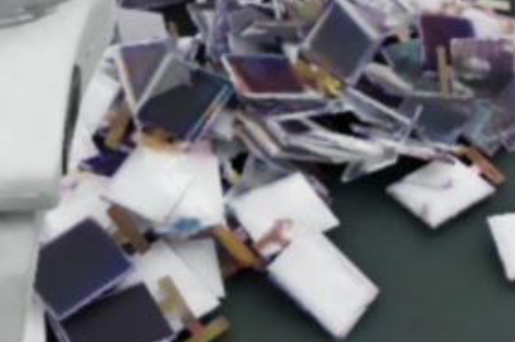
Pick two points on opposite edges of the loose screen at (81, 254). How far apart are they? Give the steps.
True size ≈ 3.5 cm
Edges: (64, 230), (105, 290)
Size in pixels = √((105 - 64)² + (290 - 230)²) = 73 px
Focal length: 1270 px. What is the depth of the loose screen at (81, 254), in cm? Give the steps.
Distance from the camera = focal length × true size / size in pixels = 1270 × 3.5 / 73 = 60.9 cm
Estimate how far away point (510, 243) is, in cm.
62.2
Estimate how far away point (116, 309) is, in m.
0.57
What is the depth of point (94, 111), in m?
0.62
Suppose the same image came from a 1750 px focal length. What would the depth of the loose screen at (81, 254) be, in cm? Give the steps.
Distance from the camera = focal length × true size / size in pixels = 1750 × 3.5 / 73 = 83.9 cm
